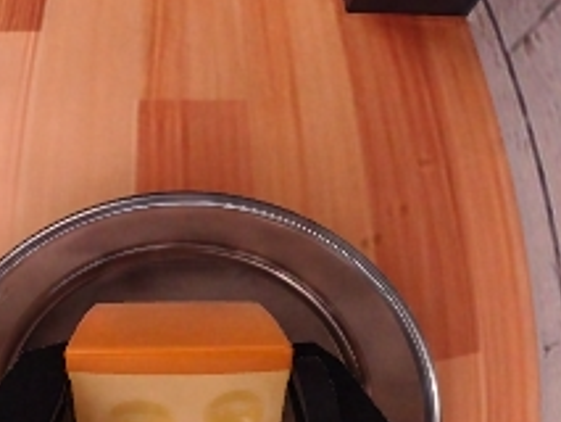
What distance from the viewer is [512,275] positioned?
138mm

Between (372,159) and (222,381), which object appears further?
(372,159)

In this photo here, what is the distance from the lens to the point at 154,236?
0.370 feet

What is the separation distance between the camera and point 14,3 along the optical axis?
12.8 cm

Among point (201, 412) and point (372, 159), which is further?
point (372, 159)

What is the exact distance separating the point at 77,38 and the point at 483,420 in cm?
15.9

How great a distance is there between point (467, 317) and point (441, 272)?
0.049 feet

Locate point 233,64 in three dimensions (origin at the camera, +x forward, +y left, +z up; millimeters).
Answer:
(137, 13, 41)

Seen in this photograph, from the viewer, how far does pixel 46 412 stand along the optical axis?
0.07 meters

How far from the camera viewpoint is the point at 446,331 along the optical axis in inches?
5.11

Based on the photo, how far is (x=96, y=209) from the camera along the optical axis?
0.298 ft

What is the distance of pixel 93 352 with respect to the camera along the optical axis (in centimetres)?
7.7

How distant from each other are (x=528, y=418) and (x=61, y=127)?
155 mm

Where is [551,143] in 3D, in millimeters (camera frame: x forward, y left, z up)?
(127, -77, 14)

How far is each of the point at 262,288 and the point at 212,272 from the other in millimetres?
13

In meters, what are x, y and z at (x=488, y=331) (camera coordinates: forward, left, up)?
(0.132, -0.059, -0.035)

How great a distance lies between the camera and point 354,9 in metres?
0.15

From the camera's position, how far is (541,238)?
0.439 ft

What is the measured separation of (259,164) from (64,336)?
0.07 metres

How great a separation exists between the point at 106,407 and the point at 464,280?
97 mm
